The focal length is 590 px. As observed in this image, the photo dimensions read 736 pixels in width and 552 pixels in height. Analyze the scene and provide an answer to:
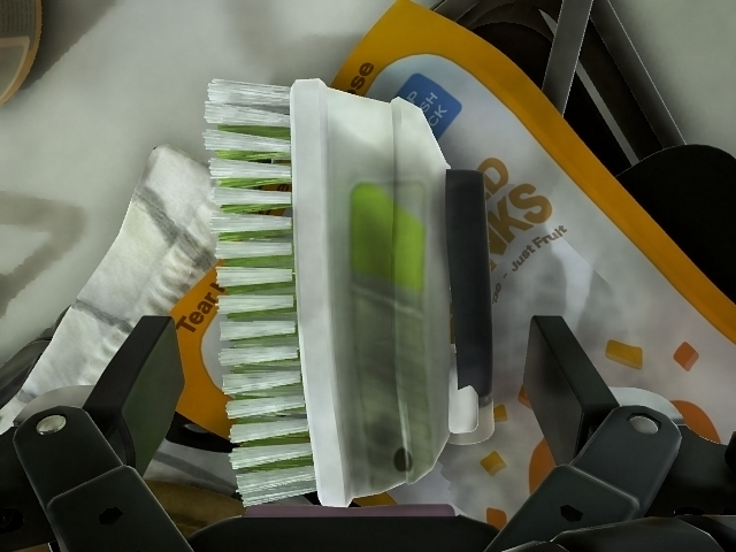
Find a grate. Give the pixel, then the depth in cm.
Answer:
(648, 93), 18.5 cm

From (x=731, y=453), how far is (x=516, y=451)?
7.6 centimetres

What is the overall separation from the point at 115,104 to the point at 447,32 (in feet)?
0.36

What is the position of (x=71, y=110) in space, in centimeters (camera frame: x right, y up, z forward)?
(-9.6, 5.4, 19.0)

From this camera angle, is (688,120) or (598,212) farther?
(688,120)

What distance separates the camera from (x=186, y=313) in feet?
0.56

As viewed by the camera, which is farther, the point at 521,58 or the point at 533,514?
the point at 521,58

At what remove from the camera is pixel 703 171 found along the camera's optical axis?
0.16 metres

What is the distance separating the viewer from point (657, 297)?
0.15m

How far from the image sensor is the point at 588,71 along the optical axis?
19.0 centimetres

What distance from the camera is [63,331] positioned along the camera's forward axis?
0.18 m

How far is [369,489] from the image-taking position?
0.15 m

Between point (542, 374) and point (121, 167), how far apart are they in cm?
15.2

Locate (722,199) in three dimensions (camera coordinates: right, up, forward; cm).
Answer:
(9.8, 2.1, 16.2)

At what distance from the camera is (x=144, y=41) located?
0.598ft

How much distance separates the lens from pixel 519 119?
0.15 metres

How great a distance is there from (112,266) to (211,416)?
0.178ft

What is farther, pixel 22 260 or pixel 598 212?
pixel 22 260
